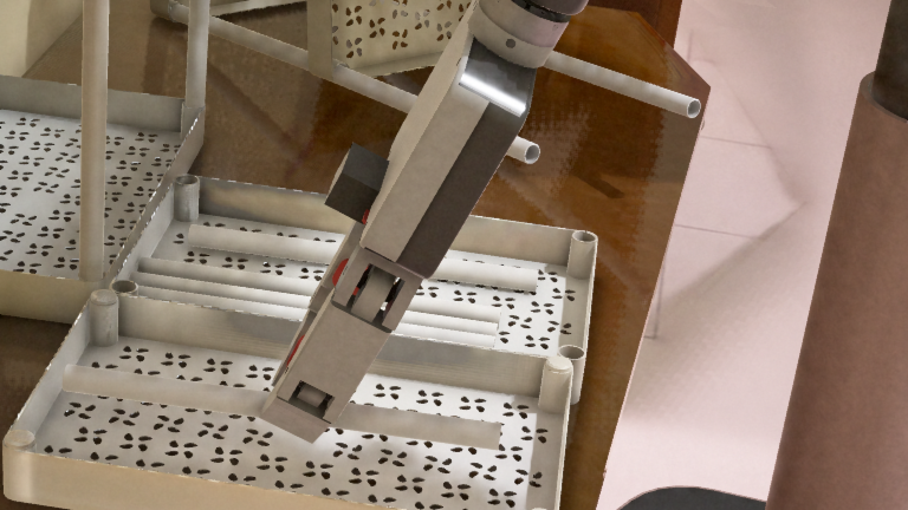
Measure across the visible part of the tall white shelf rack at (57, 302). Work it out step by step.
Real size ≈ 14.5 cm
Edges: (7, 162), (192, 162)
Apparent size = 192 − 7 = 185 px
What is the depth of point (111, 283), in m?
1.221
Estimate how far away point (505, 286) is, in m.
1.333
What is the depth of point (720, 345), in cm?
282.0
